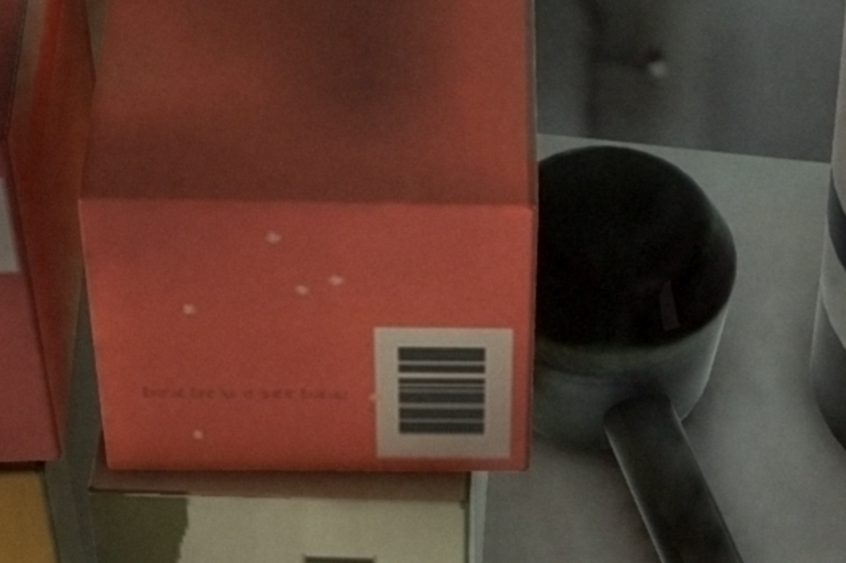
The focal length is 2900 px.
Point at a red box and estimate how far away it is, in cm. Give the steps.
Pixel: (393, 49)
Edges: (82, 164), (536, 167)
Apparent span = sqrt((536 - 82)^2 + (167 - 164)^2) = 454 px
Physical span ≈ 7.7 cm
Depth = focal length * physical span / apparent span = 2900 * 7.7 / 454 = 49.2 cm
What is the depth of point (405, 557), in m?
0.545
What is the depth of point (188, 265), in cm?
50.0
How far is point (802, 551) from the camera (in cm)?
64.0
